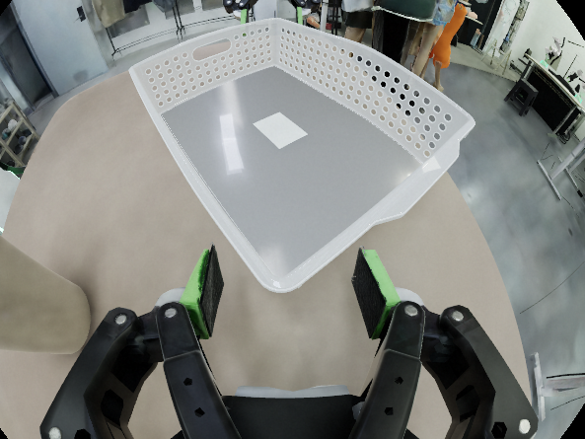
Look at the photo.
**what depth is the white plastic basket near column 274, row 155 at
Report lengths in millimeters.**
218

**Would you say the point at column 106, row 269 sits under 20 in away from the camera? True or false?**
true

